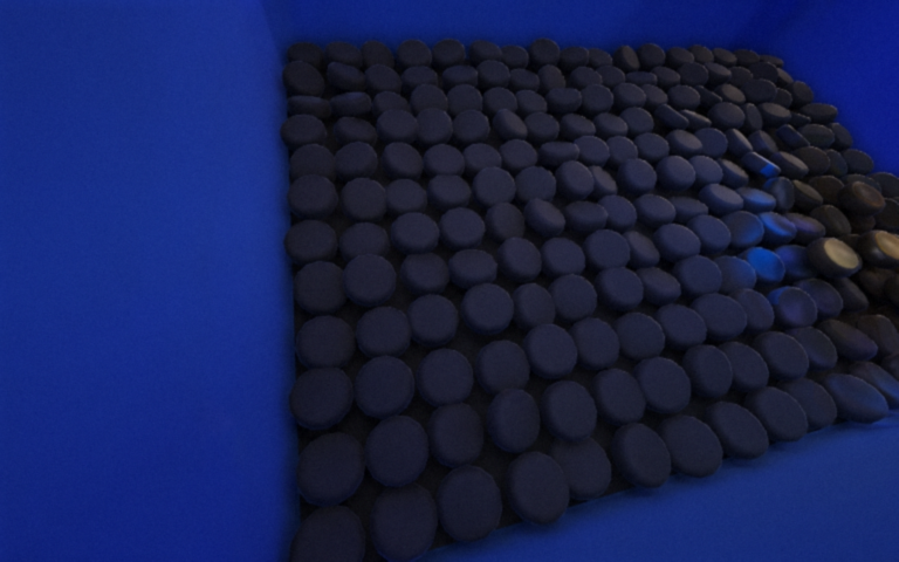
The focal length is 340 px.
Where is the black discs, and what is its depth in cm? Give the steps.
Pixel: (574, 220)
Endpoints: (572, 144), (591, 276)
Size in the image = sqrt((591 - 572)^2 + (276 - 144)^2) = 133 px
Actual size ≈ 11.5 cm
Distance = focal length * actual size / size in the image = 340 * 11.5 / 133 = 29.4 cm
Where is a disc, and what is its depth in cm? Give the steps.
Pixel: (827, 259)
Endpoints: (818, 271), (845, 244)
Size in the image = sqrt((845 - 818)^2 + (271 - 244)^2) = 38 px
Actual size ≈ 3.1 cm
Distance = focal length * actual size / size in the image = 340 * 3.1 / 38 = 27.7 cm
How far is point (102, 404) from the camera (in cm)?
7.4
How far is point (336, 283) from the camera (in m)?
0.22
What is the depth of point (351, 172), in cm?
25.1
